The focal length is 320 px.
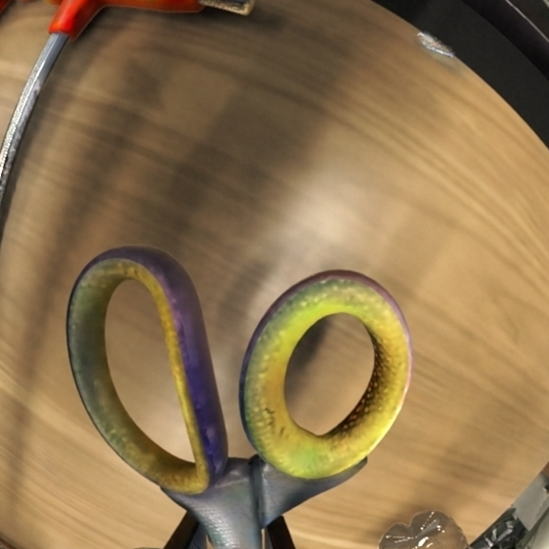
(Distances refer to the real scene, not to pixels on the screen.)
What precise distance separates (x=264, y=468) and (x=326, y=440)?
0.019 meters

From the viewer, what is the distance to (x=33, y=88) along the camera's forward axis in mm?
105

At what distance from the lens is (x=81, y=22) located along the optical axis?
0.338ft

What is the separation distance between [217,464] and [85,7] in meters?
0.195

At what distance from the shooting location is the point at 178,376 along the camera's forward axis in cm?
6.8

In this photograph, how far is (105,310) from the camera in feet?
0.239

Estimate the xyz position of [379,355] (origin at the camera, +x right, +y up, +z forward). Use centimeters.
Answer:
(2.5, -1.9, 7.4)

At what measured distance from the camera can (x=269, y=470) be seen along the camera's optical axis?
0.075m

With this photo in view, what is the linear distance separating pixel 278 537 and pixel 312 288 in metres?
0.079

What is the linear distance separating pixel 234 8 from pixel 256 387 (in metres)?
0.148

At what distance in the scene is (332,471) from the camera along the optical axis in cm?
7.4

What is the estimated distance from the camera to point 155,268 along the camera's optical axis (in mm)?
66

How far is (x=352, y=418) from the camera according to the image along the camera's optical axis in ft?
0.254

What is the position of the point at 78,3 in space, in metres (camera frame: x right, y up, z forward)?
(-0.088, 0.131, 0.095)
